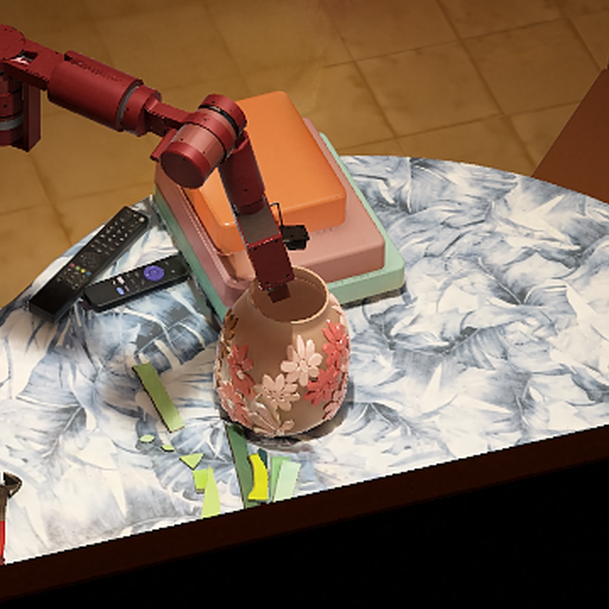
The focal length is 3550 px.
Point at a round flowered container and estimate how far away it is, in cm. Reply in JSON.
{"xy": [281, 384], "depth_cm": 430.0}
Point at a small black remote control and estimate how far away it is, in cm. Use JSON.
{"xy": [168, 273], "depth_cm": 454.5}
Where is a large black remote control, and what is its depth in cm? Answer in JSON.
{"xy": [75, 274], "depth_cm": 453.5}
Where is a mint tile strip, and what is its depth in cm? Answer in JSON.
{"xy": [291, 467], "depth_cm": 434.0}
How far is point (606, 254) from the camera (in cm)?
463.8
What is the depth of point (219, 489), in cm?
432.4
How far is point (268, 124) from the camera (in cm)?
455.6
